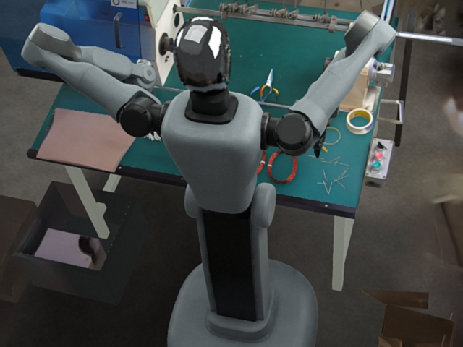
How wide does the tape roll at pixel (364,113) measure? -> Roughly 0.09 m
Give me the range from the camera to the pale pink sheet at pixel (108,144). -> Roughly 2.67 m
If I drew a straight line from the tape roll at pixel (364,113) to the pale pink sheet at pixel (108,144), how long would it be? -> Roughly 0.96 m
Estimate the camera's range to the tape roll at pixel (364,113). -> Roughly 2.61 m
